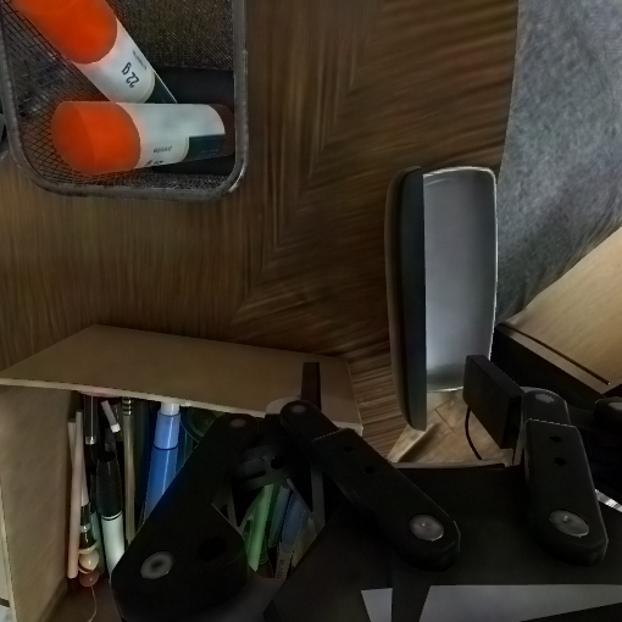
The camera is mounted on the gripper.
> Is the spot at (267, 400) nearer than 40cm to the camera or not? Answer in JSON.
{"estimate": true}
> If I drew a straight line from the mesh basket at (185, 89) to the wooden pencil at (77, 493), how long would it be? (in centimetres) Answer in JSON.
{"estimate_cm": 29.2}
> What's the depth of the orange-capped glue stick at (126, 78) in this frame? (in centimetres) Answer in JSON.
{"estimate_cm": 19.8}
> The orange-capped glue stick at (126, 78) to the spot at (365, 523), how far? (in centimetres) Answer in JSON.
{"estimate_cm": 22.2}
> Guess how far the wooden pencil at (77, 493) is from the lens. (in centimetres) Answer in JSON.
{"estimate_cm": 26.9}
